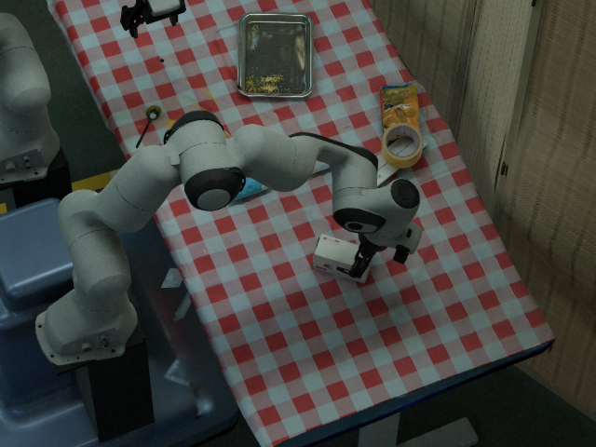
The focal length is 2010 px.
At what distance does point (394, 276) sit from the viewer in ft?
14.86

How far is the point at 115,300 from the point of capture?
4280 mm

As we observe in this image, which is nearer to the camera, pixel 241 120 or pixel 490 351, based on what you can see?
pixel 490 351

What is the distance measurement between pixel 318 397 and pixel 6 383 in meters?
0.83

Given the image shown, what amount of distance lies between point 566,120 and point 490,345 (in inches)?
21.04

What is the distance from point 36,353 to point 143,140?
1.823 feet

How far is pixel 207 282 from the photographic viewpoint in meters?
4.51

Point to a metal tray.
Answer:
(281, 62)

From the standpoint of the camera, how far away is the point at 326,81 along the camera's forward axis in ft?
15.75

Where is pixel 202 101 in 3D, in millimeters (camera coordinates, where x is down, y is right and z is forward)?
(-288, -226, 4763)

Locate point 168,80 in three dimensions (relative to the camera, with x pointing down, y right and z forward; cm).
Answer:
(-34.1, -31.0, 479.4)

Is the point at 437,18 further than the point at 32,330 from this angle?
Yes

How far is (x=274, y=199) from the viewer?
4.62 metres

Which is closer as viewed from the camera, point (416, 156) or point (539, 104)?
point (539, 104)

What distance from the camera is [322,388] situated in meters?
4.38

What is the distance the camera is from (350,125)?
15.545 feet

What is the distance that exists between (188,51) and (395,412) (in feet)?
3.49

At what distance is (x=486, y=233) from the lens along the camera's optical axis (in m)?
4.58
